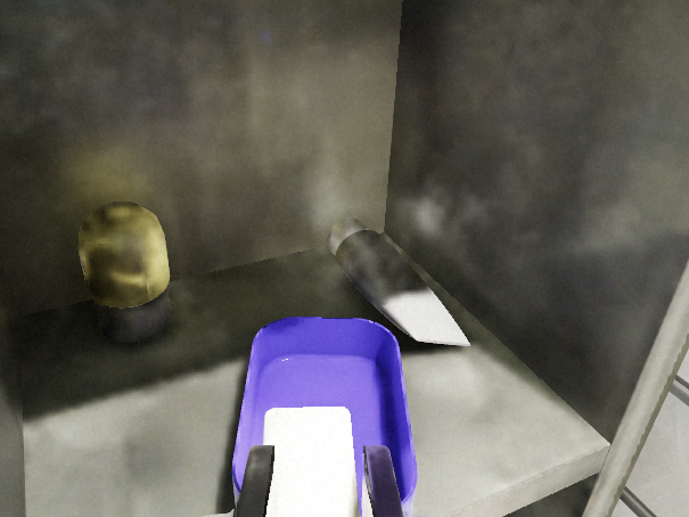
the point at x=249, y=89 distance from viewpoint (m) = 0.315
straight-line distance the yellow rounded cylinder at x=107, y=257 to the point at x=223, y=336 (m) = 0.076
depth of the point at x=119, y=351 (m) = 0.299
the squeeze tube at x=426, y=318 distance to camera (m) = 0.304
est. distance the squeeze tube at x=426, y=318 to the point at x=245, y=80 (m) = 0.159
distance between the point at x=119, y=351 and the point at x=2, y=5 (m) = 0.170
